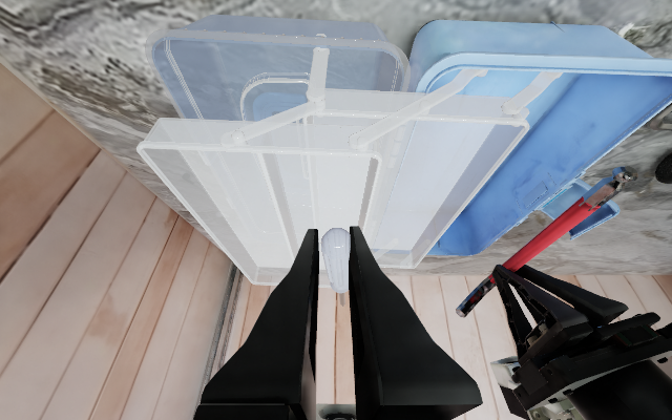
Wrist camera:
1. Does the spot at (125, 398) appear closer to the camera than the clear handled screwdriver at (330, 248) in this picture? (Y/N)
N.
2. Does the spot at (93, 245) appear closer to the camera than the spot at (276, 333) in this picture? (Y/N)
N.
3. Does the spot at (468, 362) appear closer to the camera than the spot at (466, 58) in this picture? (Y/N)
N.
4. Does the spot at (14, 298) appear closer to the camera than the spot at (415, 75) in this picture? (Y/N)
N.
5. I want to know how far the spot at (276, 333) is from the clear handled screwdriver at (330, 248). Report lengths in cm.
4.9 cm.
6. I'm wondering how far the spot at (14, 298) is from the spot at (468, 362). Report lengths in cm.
77.2 cm.
